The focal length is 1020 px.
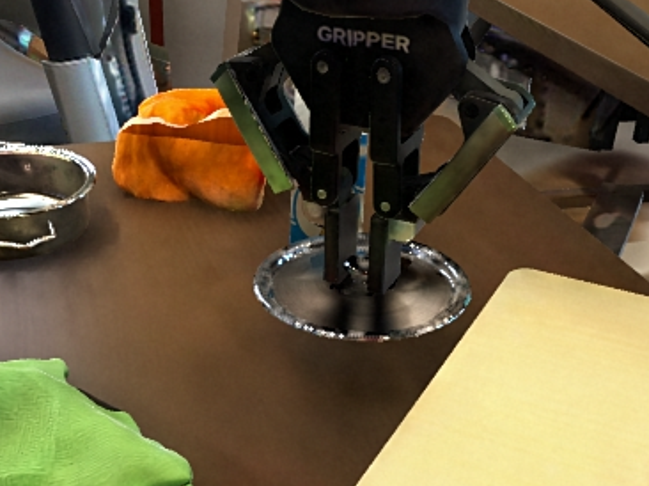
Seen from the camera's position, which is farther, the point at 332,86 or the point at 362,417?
the point at 362,417

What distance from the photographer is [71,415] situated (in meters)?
0.390

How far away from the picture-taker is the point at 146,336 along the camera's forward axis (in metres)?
0.491

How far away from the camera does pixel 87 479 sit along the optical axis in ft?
1.193

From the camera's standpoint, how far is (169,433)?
42.5 cm

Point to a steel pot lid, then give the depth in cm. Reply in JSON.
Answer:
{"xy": [298, 282], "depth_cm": 46.0}

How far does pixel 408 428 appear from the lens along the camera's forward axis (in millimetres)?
256

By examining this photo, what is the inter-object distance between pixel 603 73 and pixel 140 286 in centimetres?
25.5

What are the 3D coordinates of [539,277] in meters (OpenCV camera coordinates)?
(0.069, 0.011, 0.328)

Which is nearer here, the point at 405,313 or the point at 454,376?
the point at 454,376

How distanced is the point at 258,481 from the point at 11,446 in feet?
0.313

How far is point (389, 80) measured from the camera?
0.395 meters

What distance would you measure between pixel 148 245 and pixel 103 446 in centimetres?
21.4

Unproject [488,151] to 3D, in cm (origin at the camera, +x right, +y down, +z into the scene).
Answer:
(6.2, -3.5, 38.9)

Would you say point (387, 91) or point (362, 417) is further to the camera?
point (362, 417)

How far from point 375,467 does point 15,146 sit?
1.433ft

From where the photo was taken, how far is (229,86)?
427 millimetres

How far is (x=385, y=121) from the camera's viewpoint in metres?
0.402
